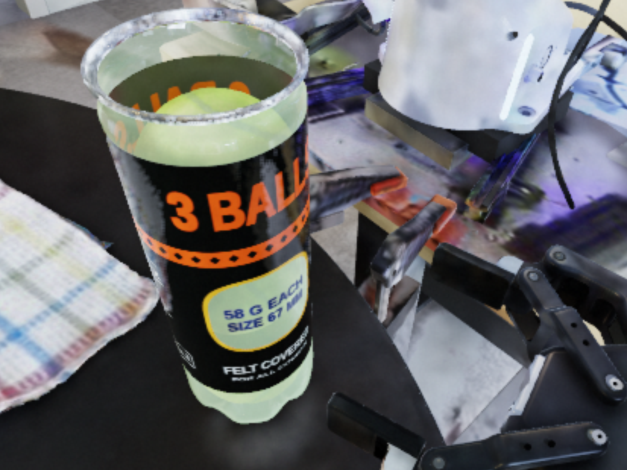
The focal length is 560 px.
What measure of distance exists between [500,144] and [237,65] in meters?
0.32

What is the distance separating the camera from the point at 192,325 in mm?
261

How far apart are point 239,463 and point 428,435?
11.1 cm

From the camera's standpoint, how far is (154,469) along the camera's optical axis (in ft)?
1.04

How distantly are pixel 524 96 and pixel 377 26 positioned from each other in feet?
0.90

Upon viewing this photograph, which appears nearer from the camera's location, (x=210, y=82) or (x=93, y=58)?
(x=93, y=58)

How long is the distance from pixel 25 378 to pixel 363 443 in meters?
0.24

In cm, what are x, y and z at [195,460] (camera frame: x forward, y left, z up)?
(32.1, 6.6, -12.8)

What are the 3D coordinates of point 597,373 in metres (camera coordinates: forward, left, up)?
(0.204, -0.108, -0.053)

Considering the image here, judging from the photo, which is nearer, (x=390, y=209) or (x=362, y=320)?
(x=362, y=320)

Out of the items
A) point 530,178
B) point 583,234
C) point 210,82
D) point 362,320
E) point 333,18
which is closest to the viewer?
point 210,82

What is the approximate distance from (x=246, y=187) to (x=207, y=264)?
0.135 feet

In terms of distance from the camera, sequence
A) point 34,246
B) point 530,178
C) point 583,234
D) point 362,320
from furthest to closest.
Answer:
point 530,178, point 583,234, point 34,246, point 362,320

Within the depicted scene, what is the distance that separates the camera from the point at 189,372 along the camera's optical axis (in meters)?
0.31

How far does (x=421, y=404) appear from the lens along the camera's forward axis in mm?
341

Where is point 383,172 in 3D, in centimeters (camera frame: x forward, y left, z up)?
(48.9, -6.1, 5.4)

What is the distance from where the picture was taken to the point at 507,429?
7.99 inches

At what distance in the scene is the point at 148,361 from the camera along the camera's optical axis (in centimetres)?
36.8

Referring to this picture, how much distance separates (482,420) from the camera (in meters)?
1.03

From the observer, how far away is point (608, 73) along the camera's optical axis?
2.111 feet

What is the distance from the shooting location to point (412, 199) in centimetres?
49.7

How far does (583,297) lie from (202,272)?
17.6 centimetres

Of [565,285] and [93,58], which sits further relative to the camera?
[565,285]
